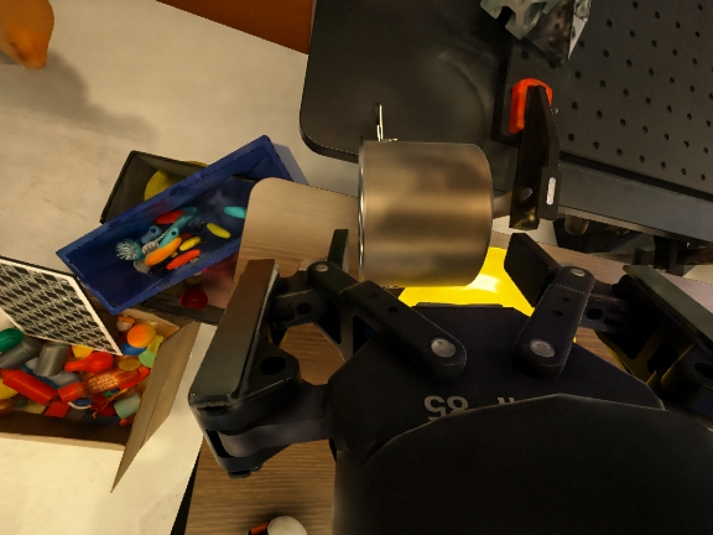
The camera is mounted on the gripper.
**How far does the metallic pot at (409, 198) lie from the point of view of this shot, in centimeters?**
Approximately 14.8 centimeters

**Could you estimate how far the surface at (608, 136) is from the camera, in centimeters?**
Approximately 23.3 centimeters

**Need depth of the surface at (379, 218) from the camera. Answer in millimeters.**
Approximately 149 millimeters

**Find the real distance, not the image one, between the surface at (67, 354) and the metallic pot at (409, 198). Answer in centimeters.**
Approximately 90.9 centimeters

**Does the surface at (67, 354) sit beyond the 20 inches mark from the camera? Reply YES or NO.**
YES

